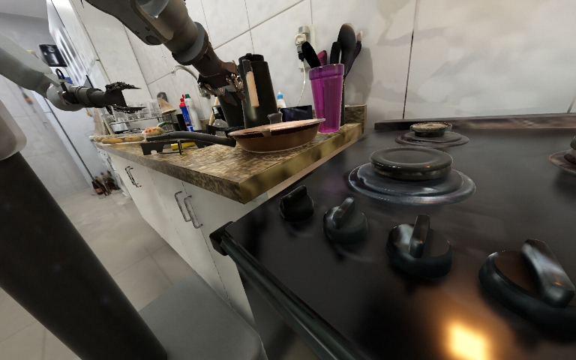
Quick one: depth of the purple cup at [327, 88]? Round it. Spell it out.
fifty-two centimetres

Give me the depth of the stove knob at [340, 217]. Round it. Spell it out.
seventeen centimetres

At what distance from the camera does the black burner cap at [397, 160] appear? Round it. Spell it out.
twenty-six centimetres

Along the viewing direction, how far away is the cupboard door at [160, 210]? Round it. Spell it out.
one hundred ten centimetres

checking depth order, point [492, 226] or point [229, 292] nearer the camera?
point [492, 226]

Tell me how much more distant point [20, 140] is than point [389, 265]. Round it. Spell it out.
twenty centimetres

